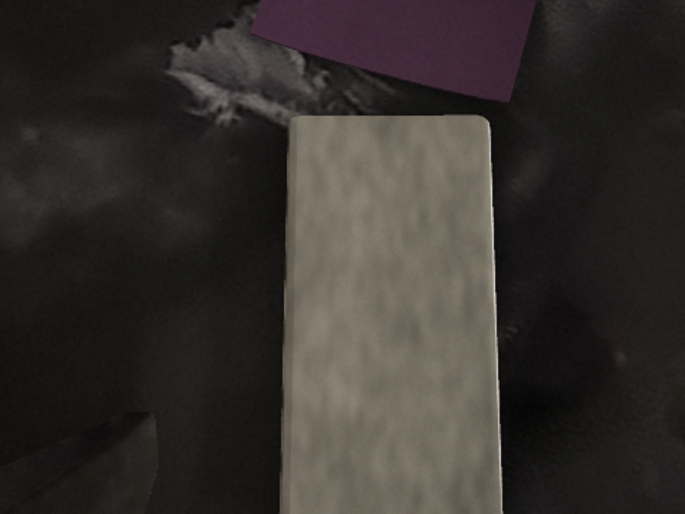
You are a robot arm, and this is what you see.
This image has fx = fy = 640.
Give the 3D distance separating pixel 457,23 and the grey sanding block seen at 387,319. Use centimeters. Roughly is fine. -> 9 centimeters.
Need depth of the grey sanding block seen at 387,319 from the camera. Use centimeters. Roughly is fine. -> 16 centimeters.
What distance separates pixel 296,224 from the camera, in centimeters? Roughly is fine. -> 16 centimeters.
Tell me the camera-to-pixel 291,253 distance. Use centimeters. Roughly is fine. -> 16 centimeters.
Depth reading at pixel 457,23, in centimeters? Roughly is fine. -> 18 centimeters.
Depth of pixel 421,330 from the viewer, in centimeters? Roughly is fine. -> 15 centimeters.
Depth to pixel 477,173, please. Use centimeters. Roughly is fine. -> 16 centimeters.
